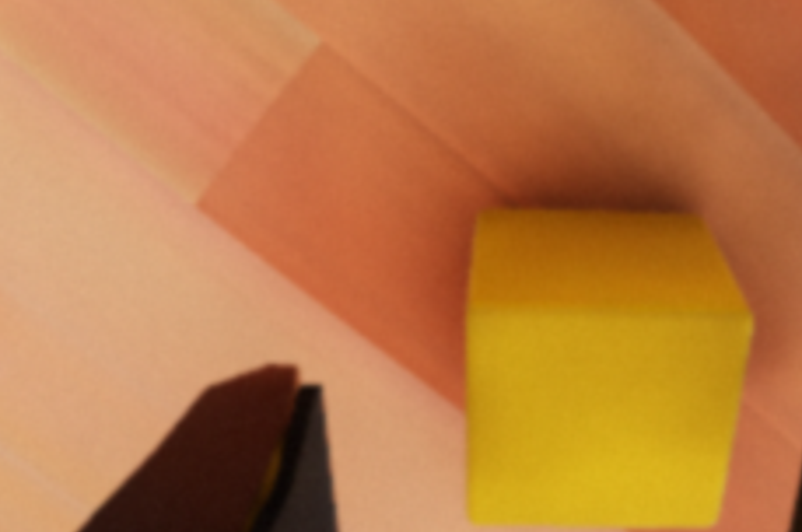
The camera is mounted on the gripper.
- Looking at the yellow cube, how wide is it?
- Best guess: 29 mm.
